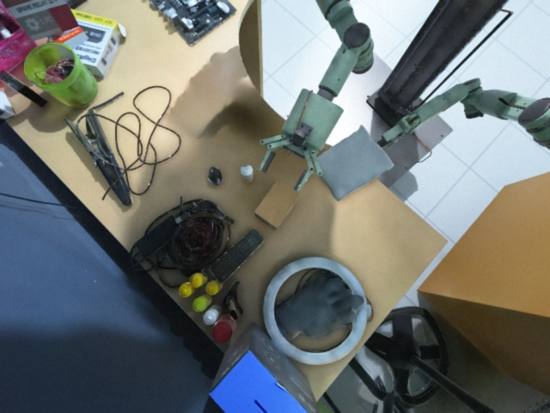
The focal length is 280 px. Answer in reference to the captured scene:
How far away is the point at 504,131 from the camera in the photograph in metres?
1.636

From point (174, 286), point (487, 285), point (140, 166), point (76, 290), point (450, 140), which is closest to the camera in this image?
point (76, 290)

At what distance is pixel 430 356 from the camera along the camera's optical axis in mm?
1348

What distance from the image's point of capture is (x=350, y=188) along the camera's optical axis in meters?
0.743

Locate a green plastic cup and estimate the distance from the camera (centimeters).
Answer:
[79,82], 71.2 centimeters

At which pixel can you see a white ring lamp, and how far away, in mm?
(270, 323), 664 mm

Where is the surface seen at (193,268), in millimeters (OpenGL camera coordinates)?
(-201, -154, -691)

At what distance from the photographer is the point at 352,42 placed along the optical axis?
1.839 feet

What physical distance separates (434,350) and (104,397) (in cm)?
145.8

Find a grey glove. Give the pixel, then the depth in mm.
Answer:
[316, 311], 670 mm

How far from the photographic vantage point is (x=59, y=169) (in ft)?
2.453

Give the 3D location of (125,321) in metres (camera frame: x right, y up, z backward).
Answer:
(-0.320, -0.247, -0.599)

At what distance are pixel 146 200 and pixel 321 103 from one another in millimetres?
506

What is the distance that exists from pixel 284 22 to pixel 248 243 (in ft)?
5.289

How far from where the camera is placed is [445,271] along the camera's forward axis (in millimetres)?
1365

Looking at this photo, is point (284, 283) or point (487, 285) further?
point (487, 285)

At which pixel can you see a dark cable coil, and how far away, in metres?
(190, 226), 0.683 metres

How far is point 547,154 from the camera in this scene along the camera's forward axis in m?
1.616

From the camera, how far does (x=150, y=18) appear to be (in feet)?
2.767

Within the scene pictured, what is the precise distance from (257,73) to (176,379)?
4.171 ft

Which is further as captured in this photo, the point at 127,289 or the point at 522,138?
the point at 522,138
